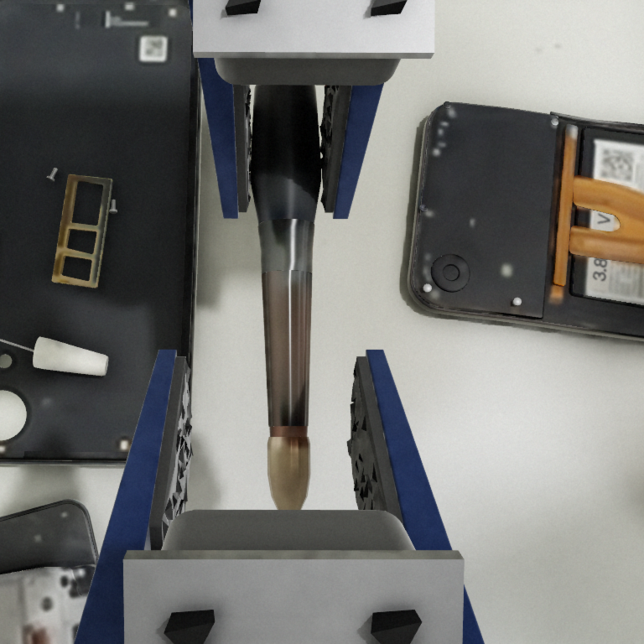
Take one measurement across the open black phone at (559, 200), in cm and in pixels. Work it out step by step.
Real span ≈ 7.4 cm
Edge pixels: (542, 327), (571, 115)
Span in pixels = √((571 − 542)² + (327 − 115)²) = 214 px
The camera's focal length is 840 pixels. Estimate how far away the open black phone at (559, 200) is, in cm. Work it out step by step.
Distance = focal length × real span ÷ span in pixels = 840 × 7.4 ÷ 214 = 29.0 cm
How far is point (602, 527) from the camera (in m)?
0.267
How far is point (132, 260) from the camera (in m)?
0.281
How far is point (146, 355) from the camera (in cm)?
27.5
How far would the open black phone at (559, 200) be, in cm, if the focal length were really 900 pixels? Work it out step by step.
Distance = focal length × real span ÷ span in pixels = 900 × 7.4 ÷ 214 = 31.1 cm
